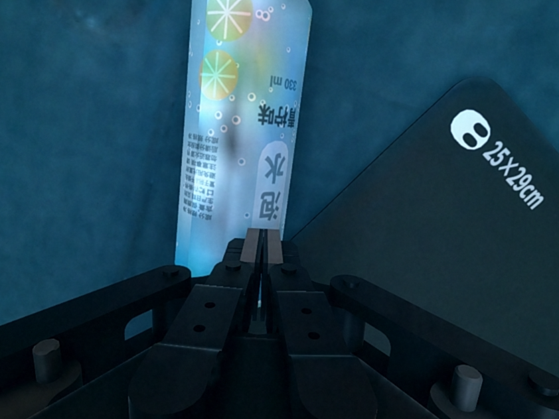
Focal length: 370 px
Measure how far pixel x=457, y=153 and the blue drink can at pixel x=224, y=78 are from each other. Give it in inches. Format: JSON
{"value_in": 5.5}

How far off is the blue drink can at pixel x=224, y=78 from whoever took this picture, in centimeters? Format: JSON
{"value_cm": 15.0}

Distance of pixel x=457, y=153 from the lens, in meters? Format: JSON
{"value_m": 0.213}

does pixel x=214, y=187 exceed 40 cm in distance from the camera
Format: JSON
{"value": false}

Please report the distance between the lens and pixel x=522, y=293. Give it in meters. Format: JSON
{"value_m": 0.237}

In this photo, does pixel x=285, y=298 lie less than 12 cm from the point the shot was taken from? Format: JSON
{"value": true}

